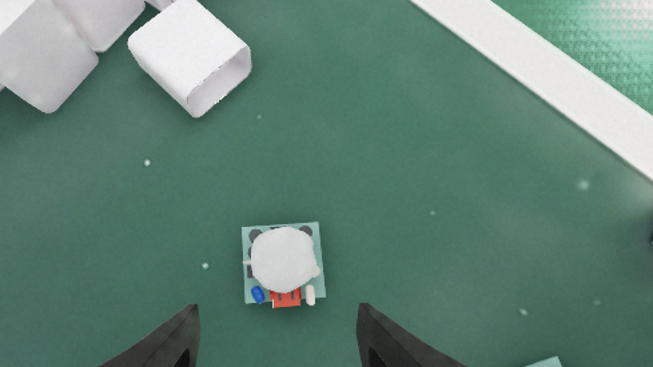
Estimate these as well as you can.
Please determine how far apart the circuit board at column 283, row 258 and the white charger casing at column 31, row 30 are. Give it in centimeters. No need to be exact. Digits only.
17

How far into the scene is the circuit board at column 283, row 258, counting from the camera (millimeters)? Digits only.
158

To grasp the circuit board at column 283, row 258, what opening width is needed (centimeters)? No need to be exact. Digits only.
5

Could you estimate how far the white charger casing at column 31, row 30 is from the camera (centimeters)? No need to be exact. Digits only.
16

